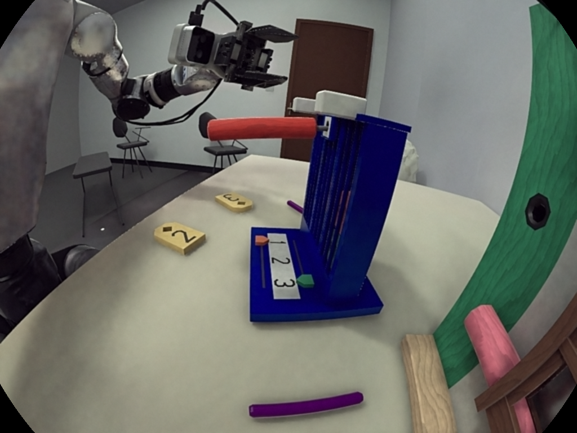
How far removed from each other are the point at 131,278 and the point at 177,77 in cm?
31.2

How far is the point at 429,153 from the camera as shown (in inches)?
41.93

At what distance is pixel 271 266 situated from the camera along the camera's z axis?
198 millimetres

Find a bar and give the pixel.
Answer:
(488, 353)

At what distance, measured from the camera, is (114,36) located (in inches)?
6.96

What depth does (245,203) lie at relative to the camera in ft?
1.070

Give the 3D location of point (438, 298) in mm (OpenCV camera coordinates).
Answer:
(154, 84, 190)

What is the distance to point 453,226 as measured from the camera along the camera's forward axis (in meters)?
0.363

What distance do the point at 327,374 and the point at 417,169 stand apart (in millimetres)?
1157

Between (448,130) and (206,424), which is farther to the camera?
(448,130)

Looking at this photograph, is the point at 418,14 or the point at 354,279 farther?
the point at 418,14

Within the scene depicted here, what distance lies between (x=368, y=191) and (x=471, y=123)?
946mm

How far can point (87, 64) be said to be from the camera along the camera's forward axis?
0.186 metres

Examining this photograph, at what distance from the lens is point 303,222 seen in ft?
0.793

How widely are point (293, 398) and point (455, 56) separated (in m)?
1.343

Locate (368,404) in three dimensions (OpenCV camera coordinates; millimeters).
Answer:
(49, 114, 101)

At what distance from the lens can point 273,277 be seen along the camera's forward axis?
0.186 m

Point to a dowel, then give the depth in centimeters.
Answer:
(297, 406), 9.4 centimeters

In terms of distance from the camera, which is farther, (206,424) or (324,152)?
(324,152)
